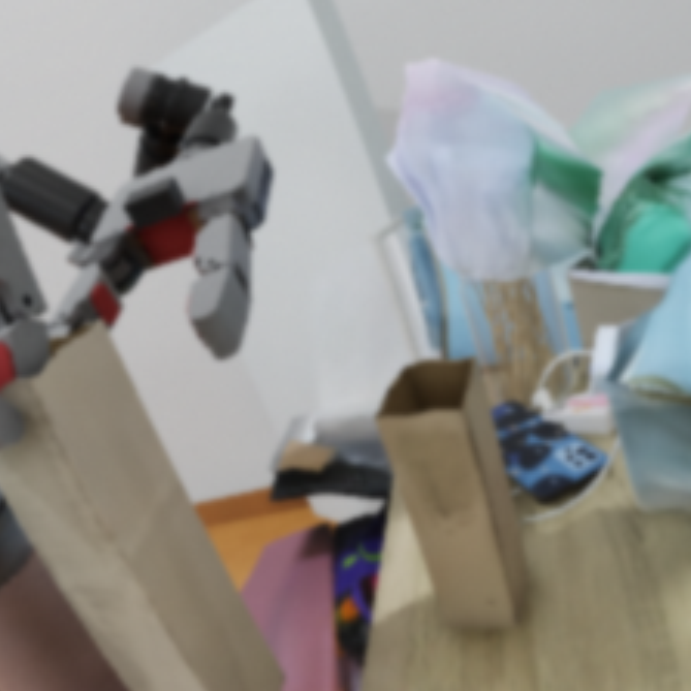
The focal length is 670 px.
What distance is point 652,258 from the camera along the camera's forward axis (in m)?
0.61

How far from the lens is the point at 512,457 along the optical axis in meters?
0.60

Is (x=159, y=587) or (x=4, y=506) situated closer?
(x=159, y=587)

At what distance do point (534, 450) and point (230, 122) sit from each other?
1.478 ft

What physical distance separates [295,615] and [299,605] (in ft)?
0.09

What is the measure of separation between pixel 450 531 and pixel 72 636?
45.8 cm

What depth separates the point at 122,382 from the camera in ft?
1.16

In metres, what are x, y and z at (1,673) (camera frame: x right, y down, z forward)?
(-0.365, 0.329, 0.579)

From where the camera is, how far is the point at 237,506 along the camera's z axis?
218.8cm

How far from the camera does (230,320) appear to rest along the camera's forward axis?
0.40 meters

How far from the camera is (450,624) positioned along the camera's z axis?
1.480 ft

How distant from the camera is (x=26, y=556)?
2.016ft

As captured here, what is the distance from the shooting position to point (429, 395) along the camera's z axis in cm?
43.8

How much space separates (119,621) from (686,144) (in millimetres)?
754

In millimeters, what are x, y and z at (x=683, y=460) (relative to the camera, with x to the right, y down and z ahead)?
(251, 77, 451)

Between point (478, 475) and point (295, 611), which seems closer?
point (478, 475)

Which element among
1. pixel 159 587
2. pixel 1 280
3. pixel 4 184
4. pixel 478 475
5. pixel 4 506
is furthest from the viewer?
pixel 4 184
